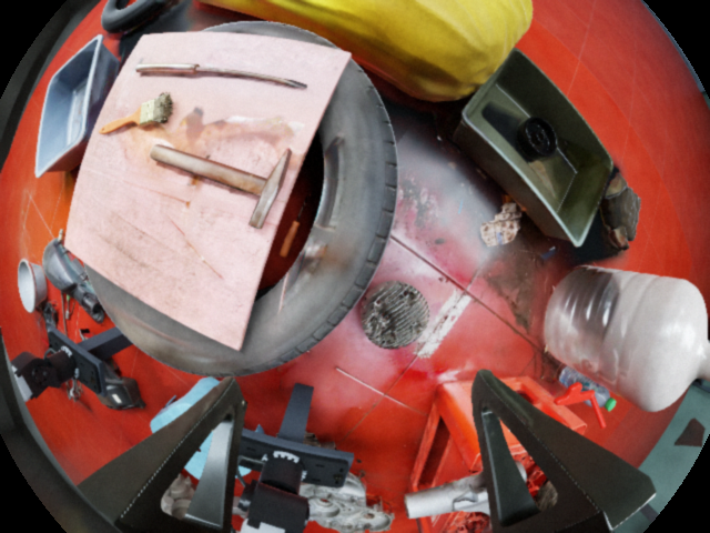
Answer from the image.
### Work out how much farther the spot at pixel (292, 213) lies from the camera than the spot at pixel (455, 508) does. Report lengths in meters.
0.263

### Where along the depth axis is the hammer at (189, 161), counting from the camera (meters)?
0.284

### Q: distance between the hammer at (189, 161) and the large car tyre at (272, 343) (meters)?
0.265

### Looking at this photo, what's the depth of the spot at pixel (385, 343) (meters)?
0.513

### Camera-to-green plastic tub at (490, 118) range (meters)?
0.511

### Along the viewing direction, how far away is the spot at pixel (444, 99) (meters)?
0.439

